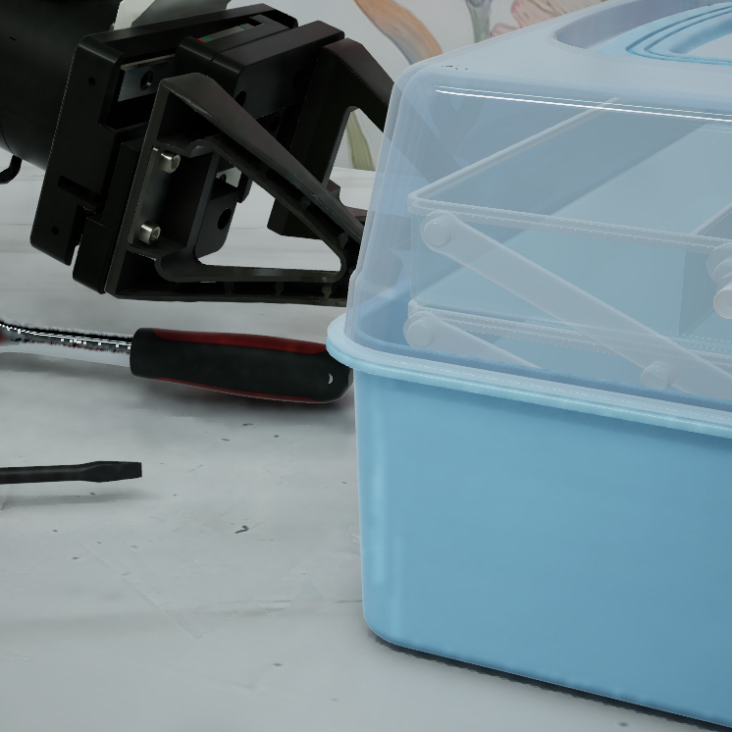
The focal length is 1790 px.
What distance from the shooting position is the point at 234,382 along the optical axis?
538 millimetres

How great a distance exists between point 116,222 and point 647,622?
7.56 inches

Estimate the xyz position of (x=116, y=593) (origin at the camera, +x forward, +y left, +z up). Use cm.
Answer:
(41.8, 5.9, -5.3)

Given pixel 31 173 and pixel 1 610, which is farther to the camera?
pixel 31 173

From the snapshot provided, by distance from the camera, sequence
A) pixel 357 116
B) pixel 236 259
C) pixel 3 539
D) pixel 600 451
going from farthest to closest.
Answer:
pixel 357 116, pixel 236 259, pixel 3 539, pixel 600 451

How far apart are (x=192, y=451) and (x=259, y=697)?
0.461 feet

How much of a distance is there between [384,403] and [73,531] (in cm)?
11.5

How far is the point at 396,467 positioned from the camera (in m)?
0.376

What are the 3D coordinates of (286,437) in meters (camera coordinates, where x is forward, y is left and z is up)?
(0.516, 0.023, -0.021)

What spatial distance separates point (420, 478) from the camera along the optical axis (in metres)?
0.374

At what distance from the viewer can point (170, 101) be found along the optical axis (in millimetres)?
462

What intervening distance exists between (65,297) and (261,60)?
17.2 cm

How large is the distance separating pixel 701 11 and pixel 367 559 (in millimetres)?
186

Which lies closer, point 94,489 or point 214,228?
point 94,489

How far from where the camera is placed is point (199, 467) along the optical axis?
1.617 feet

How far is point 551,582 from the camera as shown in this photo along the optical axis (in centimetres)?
36.8

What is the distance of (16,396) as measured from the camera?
544mm

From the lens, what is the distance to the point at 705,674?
0.358 meters

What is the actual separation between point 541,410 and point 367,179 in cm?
48.9

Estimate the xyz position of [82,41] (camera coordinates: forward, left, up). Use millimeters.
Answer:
(473, 75, 86)

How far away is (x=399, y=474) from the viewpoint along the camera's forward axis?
0.376 m

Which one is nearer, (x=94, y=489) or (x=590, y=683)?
(x=590, y=683)

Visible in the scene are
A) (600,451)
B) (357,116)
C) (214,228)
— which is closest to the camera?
(600,451)
